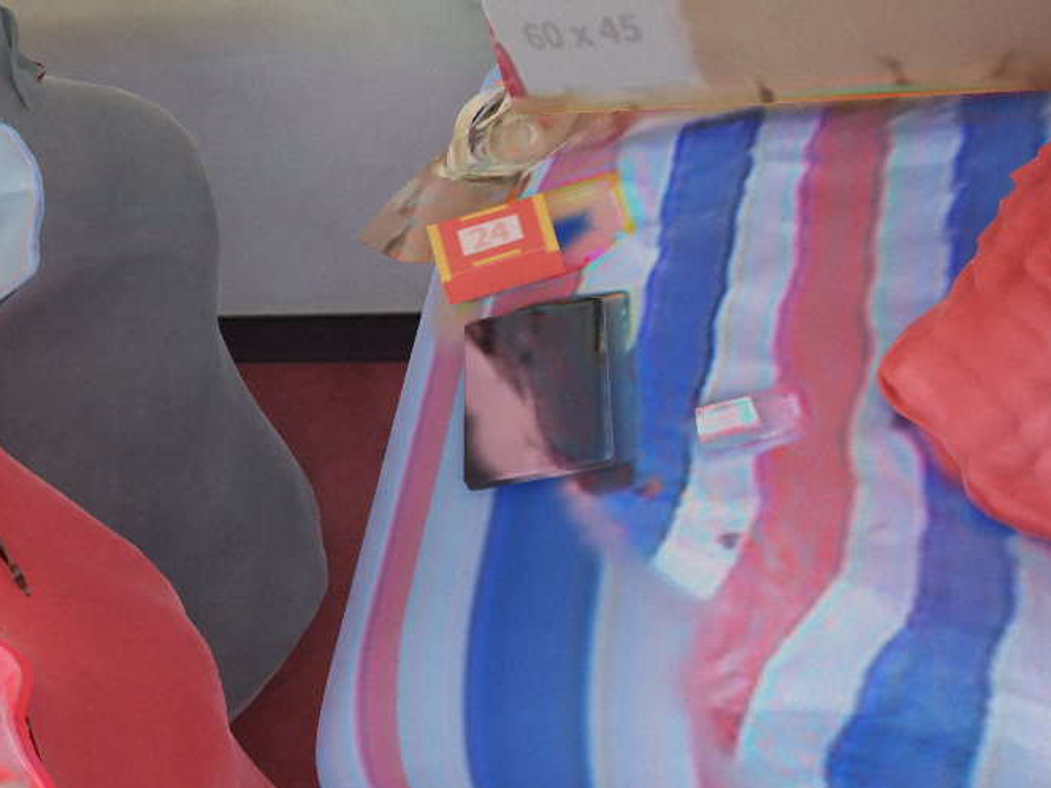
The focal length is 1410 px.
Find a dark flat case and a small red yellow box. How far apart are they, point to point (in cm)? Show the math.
Dark flat case: pixel (560, 379), depth ≈ 96.7 cm
Small red yellow box: pixel (490, 244), depth ≈ 102.7 cm
Offset in the image plane ≈ 11.1 cm
Depth offset = 102.7 − 96.7 = 6.0 cm
Total distance = √(offset in the image plane² + depth offset²) = √(11.1² + 6.0²) = 12.6 cm
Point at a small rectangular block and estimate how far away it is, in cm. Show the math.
Pixel: (745, 422)
Edges: (697, 430), (759, 416)
Size in pixels = √((759 − 697)² + (430 − 416)²) = 64 px
Physical size ≈ 4.0 cm
Depth = focal length × physical size ÷ size in pixels = 1410 × 4.0 ÷ 64 = 88.1 cm
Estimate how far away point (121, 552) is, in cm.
88.7
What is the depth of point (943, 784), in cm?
79.6
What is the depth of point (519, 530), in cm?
91.8
